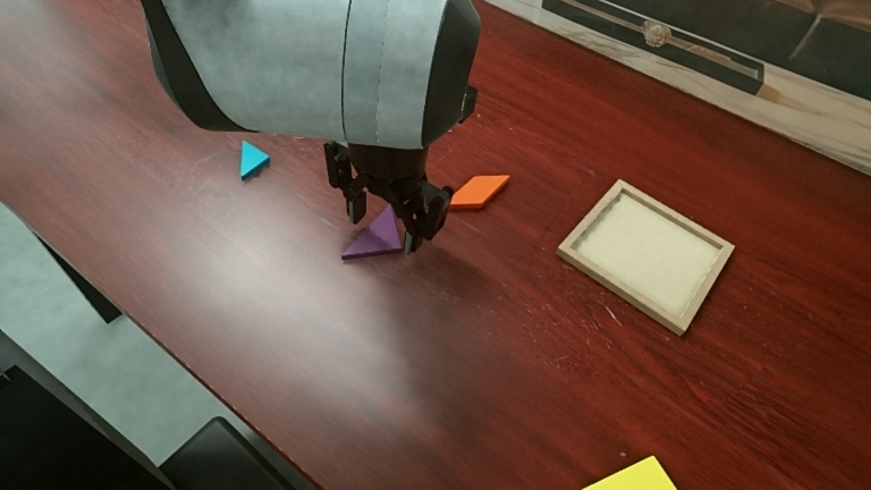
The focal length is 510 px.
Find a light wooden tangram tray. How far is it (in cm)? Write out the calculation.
Position in the image: (664, 268)
Edge pixels: (589, 213), (707, 291)
Apparent size = √((707 − 589)² + (291 − 213)²) = 141 px
Physical size ≈ 15.7 cm
Distance from the camera = focal length × physical size / apparent size = 510 × 15.7 / 141 = 56.8 cm
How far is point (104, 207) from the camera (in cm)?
57.0
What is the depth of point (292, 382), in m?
0.469
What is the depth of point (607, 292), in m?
0.572
